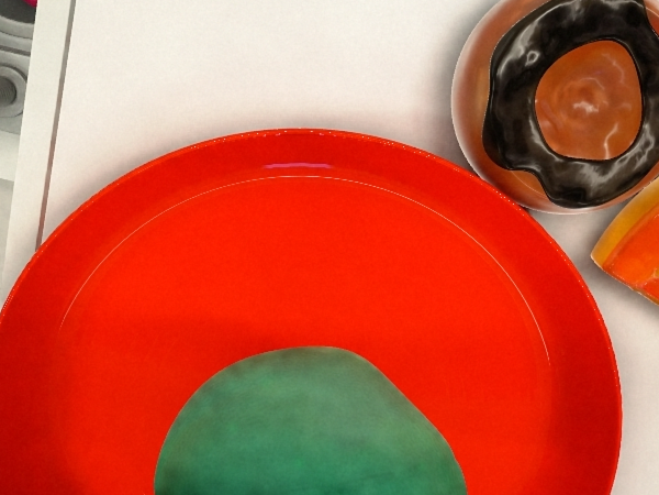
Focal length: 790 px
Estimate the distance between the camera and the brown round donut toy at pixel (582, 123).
20.0 centimetres
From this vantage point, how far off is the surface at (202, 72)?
21.2 centimetres
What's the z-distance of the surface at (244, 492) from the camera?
14.2 centimetres
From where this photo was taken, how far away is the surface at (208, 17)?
20.8 centimetres
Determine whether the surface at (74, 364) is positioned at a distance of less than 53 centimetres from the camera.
yes
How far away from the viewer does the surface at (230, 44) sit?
21.0 centimetres
